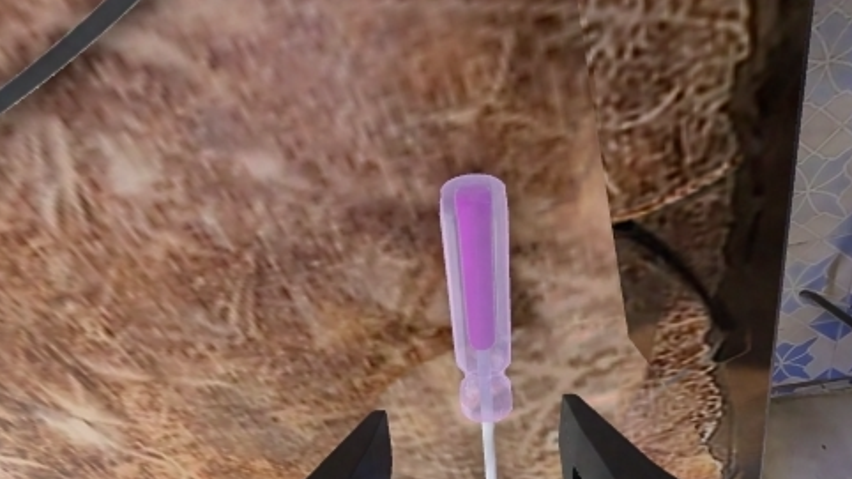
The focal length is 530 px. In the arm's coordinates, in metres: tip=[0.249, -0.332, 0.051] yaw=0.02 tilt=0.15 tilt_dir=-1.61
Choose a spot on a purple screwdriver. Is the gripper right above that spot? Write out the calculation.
Purple screwdriver: at (464, 225)
Going straight down, the gripper lands at: (473, 320)
Error right in the picture: about -0.001 m
Error up in the picture: about 0.029 m
Picture right, in the arm's axes = (cos(yaw), sin(yaw)) = (cos(0.02), sin(0.02)) = (1.000, 0.020)
Picture up, in the arm's axes = (-sin(yaw), cos(yaw)) = (-0.020, 1.000)
Move = error right * picture right + error up * picture up = -0.001 * (1.000, 0.020) + 0.029 * (-0.020, 1.000) = (-0.002, 0.029) m
New position = tip + move = (0.249, -0.332) + (-0.002, 0.029) = (0.247, -0.303) m
Distance to move = sqrt((-0.002)^2 + 0.029^2) = 0.029 m
Lined up (within 0.02 m)? 0.029 >= 0.02, so no
